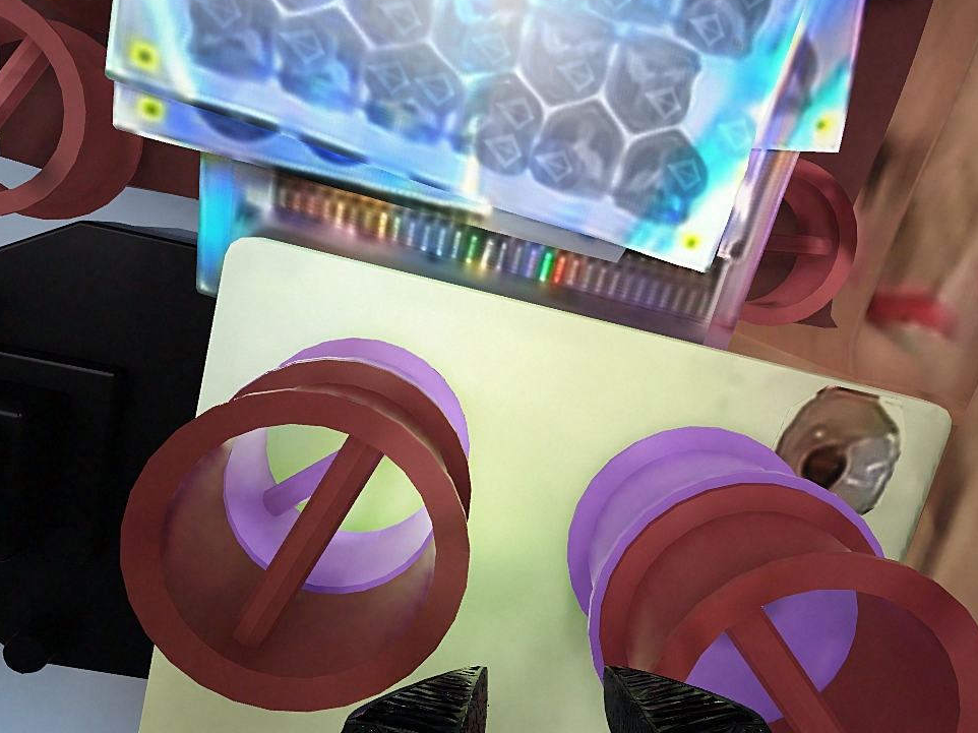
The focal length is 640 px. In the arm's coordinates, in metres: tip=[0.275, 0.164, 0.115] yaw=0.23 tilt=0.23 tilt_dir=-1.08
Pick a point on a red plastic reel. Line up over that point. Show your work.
Red plastic reel: pixel (920, 652)
Going straight down, the gripper lands at: (513, 478)
Gap right in the image ≈ 0.149 m
Gap up in the image ≈ -0.030 m
Image right, in the arm's axes = (cos(yaw), sin(yaw)) = (cos(0.23), sin(0.23)) = (0.974, 0.228)
Image up, in the arm's axes = (-sin(yaw), cos(yaw)) = (-0.228, 0.974)
Move = gap right × image right + gap up × image up = 0.149 × (0.974, 0.228) + (-0.030) × (-0.228, 0.974) = (0.152, 0.005) m
Target = tip + move = (0.275, 0.164) + (0.152, 0.005) = (0.427, 0.169) m
Distance to move = √(0.152² + 0.005²) = 0.152 m
Lined up before moving (within 0.02 m)? 0.152 ≥ 0.02, so no
